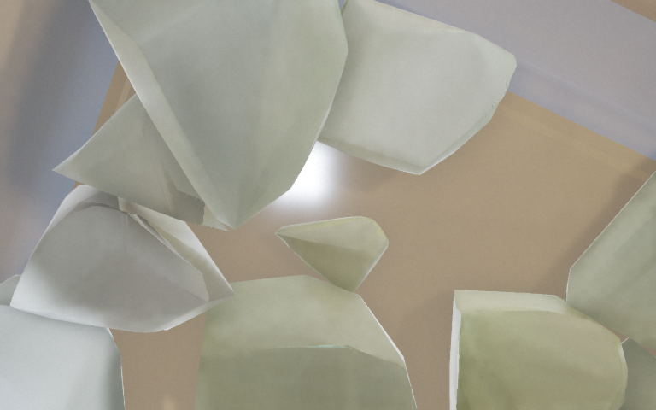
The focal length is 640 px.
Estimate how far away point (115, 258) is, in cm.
10.1
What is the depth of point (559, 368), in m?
0.104
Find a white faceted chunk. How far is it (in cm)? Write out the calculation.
Location: (96, 284)
Edges: (38, 241), (213, 307)
Apparent size = √((213 - 38)² + (307 - 241)²) = 187 px
Real size ≈ 3.2 cm
Distance = focal length · real size / apparent size = 640 · 3.2 / 187 = 11.0 cm
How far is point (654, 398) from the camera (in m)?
0.106
